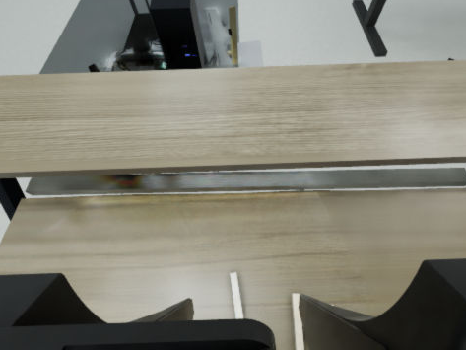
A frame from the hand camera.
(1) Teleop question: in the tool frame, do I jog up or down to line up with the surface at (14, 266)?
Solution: down
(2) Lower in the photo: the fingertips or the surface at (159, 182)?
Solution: the fingertips
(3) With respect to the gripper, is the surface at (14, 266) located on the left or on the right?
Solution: left
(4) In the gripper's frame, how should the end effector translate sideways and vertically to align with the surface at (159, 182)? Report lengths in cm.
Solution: left by 14.8; down by 7.1
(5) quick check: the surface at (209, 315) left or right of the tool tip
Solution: left
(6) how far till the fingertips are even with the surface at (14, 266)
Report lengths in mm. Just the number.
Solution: 198
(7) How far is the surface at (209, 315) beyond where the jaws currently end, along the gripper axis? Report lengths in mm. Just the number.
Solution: 140
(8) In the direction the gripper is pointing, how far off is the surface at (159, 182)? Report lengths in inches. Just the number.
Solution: 11.9
